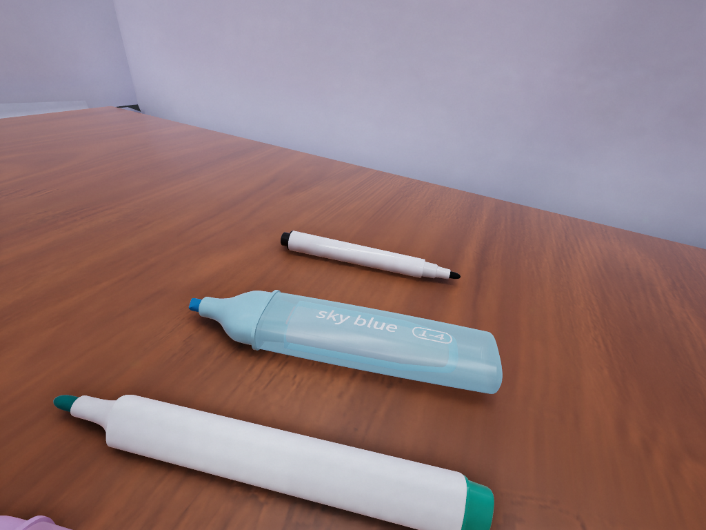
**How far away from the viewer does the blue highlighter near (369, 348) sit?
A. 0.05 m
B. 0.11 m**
B.

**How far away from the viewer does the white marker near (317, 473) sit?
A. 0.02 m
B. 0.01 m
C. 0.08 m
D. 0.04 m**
C.

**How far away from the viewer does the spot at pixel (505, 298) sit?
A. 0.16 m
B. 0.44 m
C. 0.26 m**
A.

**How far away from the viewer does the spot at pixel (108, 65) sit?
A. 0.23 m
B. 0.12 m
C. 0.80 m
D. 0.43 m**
D.

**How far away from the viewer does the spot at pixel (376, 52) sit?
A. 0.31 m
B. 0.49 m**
A.

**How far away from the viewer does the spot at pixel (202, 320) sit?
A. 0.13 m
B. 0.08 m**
A.

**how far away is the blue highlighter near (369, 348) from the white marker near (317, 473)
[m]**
0.04 m

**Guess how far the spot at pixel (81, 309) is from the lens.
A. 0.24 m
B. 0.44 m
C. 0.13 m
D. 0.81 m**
C.

